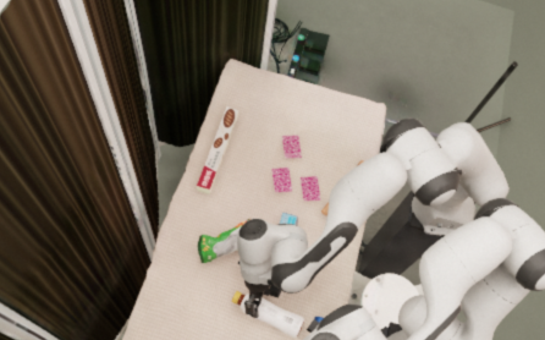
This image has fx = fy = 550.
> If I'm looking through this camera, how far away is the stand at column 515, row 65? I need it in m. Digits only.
2.06
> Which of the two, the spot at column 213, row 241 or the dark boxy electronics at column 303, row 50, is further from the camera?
dark boxy electronics at column 303, row 50
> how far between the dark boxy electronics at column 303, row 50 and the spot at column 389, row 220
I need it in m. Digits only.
1.21
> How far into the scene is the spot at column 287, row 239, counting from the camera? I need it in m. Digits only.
1.36
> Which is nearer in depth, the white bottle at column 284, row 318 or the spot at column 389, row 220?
white bottle at column 284, row 318
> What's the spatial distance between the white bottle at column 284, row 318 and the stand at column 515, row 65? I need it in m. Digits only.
1.30
